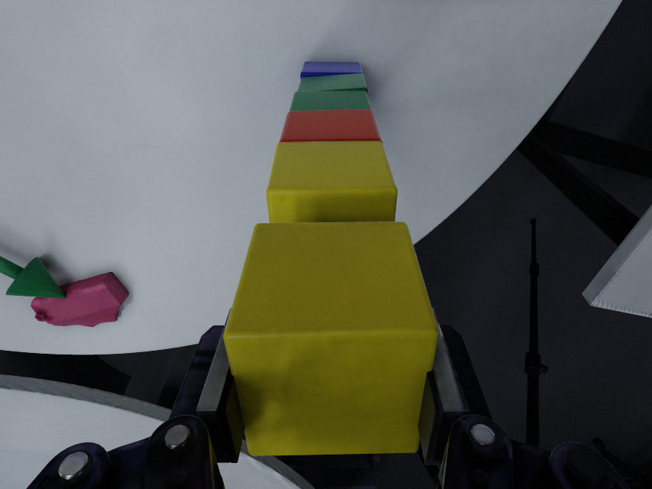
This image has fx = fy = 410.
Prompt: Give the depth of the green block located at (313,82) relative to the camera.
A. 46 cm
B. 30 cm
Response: B

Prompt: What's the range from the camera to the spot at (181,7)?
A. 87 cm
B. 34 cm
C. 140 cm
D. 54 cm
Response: B

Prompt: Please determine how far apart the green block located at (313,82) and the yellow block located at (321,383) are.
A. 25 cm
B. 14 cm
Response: A

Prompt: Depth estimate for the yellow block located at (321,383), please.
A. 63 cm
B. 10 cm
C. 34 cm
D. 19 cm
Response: B

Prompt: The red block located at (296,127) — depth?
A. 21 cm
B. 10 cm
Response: A

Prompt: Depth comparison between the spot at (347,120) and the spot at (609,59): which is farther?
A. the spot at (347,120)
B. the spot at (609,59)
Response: B

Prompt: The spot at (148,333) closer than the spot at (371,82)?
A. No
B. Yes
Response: A

